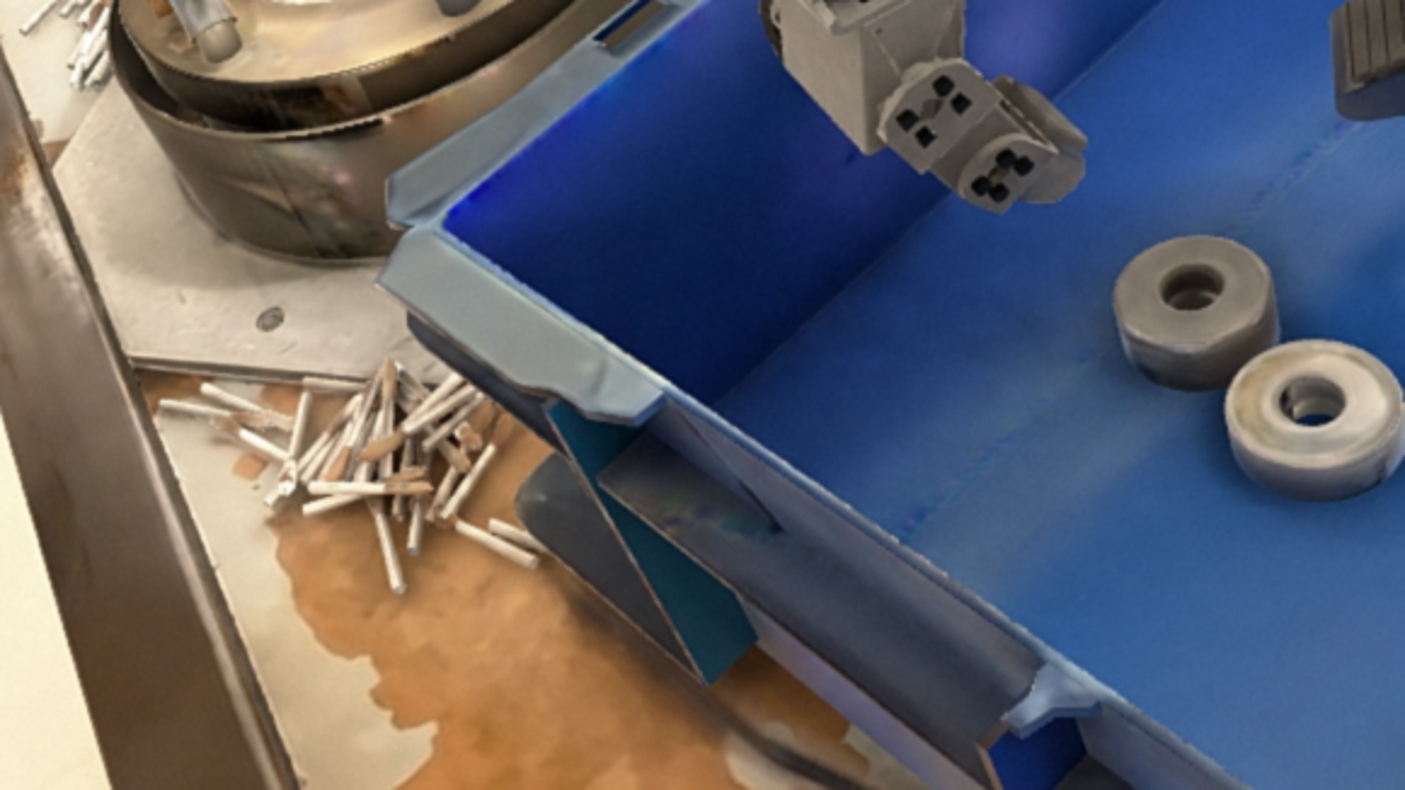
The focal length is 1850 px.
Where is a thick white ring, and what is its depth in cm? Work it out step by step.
Pixel: (1352, 461)
Edge pixels: (1315, 339), (1315, 501)
Size in the image = 501 - 339 = 162 px
Actual size ≈ 3.9 cm
Distance from the camera = focal length * actual size / size in the image = 1850 * 3.9 / 162 = 44.5 cm
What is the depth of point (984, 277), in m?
0.503
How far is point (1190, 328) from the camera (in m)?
0.443
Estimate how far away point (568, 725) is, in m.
0.466
